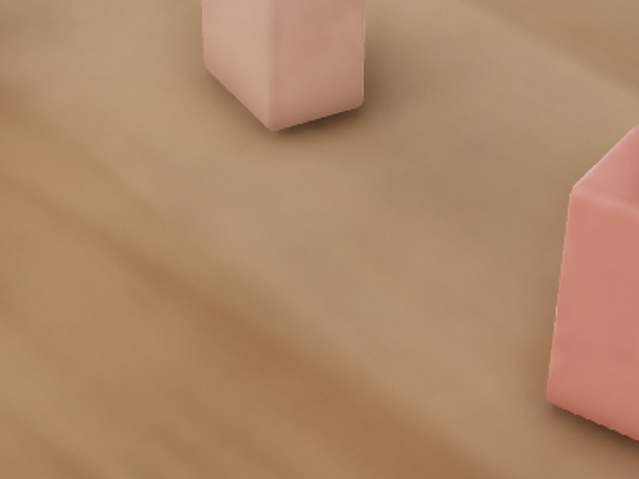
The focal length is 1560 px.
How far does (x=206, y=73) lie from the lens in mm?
310

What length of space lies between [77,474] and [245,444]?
0.079 ft

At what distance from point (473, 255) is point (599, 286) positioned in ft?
0.16

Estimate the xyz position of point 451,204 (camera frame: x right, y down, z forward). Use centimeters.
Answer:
(2.3, -0.6, 27.2)

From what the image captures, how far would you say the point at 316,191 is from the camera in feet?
0.91

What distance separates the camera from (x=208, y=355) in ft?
0.78

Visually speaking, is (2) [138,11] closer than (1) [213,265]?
No

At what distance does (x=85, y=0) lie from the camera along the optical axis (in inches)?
13.23

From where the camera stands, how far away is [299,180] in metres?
0.28

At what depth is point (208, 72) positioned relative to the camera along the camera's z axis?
0.31m

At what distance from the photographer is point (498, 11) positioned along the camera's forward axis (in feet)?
1.09

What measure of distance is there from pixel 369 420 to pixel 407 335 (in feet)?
0.07

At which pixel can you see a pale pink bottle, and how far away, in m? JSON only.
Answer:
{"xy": [296, 73], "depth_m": 0.286}

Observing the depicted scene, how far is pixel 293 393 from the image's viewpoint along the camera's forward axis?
231 millimetres

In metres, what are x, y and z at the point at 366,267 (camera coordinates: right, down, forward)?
(0.008, 0.005, 0.257)
